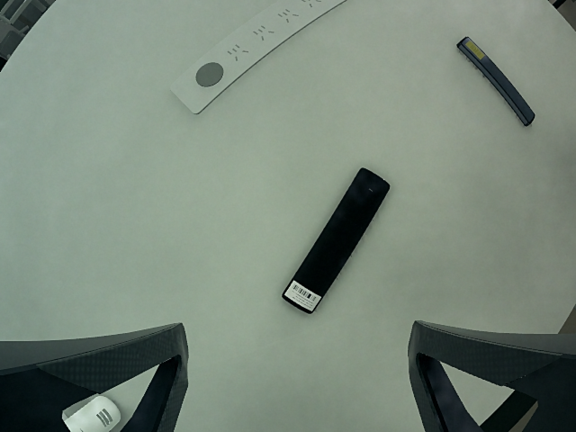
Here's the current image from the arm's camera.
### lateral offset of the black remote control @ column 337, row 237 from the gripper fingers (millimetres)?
That's 42 mm right.

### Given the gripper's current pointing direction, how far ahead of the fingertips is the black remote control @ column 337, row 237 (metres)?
About 0.168 m, forward only.

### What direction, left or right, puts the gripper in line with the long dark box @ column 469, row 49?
That's right.

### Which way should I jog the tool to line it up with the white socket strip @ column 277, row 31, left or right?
My answer: left.

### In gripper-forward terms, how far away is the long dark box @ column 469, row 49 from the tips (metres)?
0.201 m.

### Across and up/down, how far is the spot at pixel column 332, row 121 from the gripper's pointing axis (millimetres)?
Shift 43 mm right and 112 mm up.

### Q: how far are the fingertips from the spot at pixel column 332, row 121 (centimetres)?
23.5 cm away.

